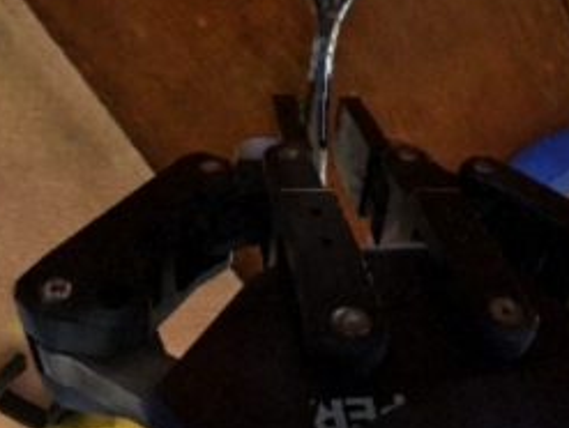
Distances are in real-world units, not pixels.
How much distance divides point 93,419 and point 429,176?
0.261m

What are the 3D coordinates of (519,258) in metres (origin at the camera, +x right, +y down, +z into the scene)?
(0.059, 0.012, 0.128)

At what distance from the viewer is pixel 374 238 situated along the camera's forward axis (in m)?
0.138

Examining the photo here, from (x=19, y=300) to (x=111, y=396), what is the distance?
0.021 metres

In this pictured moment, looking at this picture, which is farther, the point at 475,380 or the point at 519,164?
the point at 519,164

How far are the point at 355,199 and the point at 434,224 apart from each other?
0.166 feet

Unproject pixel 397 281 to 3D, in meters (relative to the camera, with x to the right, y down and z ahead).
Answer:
(0.020, 0.012, 0.094)

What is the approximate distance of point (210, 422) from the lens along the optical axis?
0.067 meters

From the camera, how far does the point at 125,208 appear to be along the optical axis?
10.1 centimetres

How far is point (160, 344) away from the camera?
0.086 metres

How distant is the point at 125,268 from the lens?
0.285 feet

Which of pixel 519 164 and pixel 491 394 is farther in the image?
pixel 519 164

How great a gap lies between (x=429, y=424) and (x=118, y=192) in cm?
19.4

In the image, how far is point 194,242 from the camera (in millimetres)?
125

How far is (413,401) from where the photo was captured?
4.8cm

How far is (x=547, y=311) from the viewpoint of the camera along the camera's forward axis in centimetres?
9.0

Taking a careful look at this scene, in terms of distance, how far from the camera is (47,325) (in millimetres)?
77

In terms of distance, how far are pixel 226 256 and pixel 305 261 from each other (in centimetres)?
4.5

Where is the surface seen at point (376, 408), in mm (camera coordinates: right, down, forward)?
(13, 26, 71)
